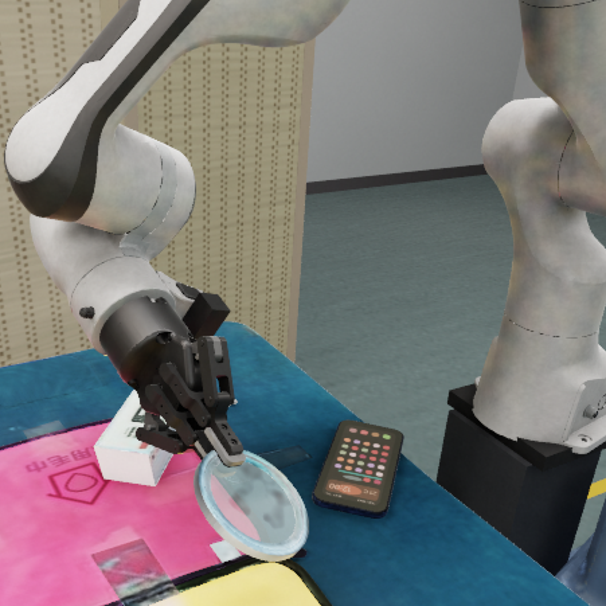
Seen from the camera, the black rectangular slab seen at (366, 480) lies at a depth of 32 in.
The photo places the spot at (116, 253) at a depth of 26 in.
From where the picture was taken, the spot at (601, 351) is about 36 in away.
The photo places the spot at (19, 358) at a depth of 61 in.
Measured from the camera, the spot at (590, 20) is 26 in away.
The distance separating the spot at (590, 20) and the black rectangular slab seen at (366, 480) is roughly 20 in.
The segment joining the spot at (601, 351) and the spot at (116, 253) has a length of 24 in.
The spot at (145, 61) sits 22 in from the camera.
